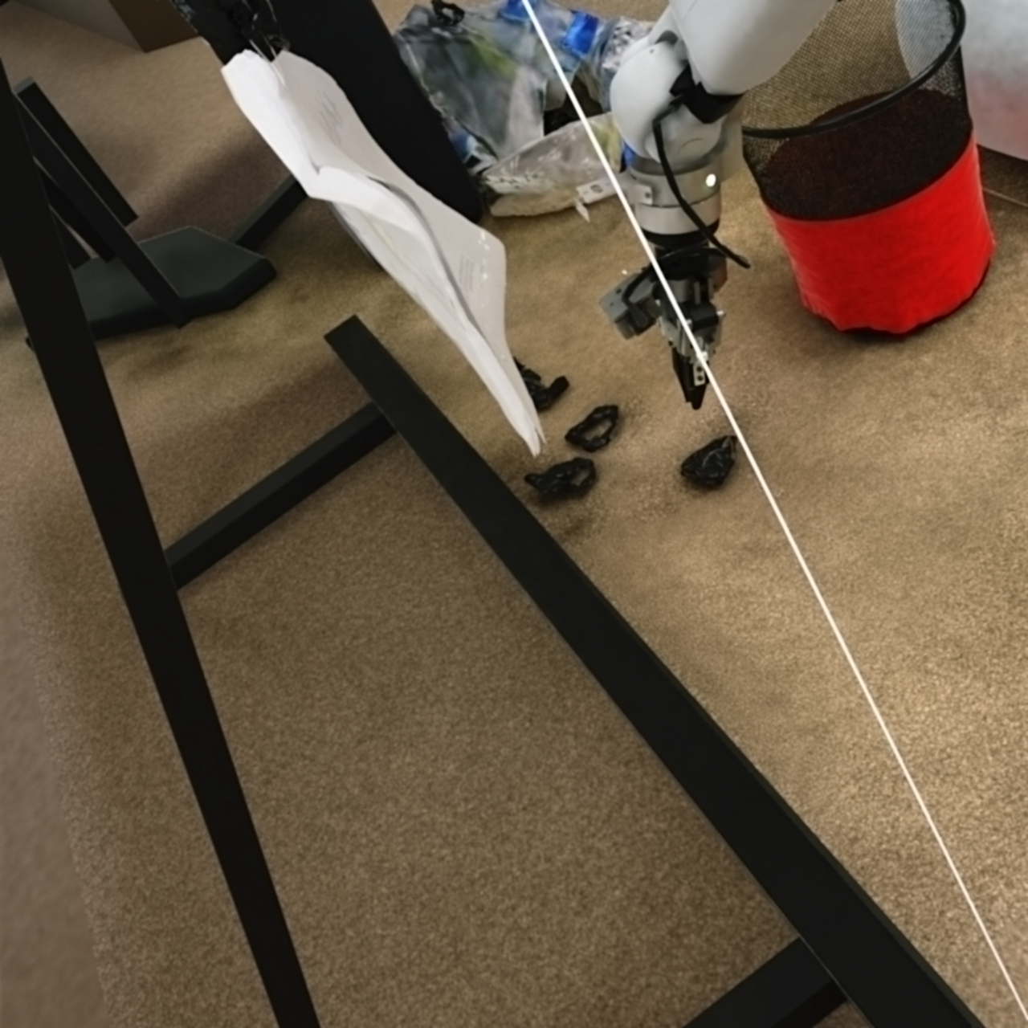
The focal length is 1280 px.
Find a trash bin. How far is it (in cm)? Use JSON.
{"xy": [864, 169], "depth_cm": 136.4}
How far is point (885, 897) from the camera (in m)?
0.908
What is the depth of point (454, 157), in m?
1.776
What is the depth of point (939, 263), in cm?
122.9
